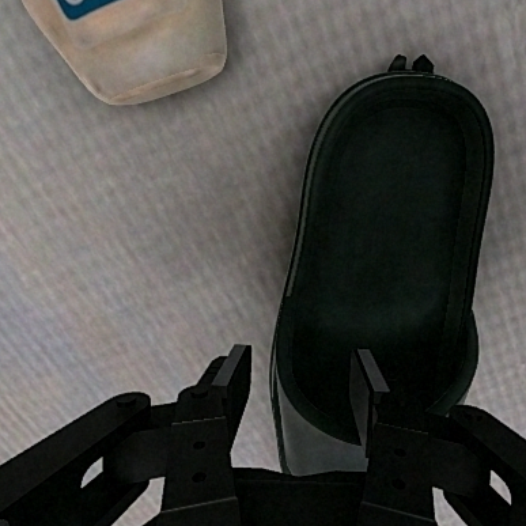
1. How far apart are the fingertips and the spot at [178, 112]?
14.0 centimetres
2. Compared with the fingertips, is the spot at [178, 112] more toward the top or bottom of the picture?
top
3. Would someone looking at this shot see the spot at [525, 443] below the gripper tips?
yes
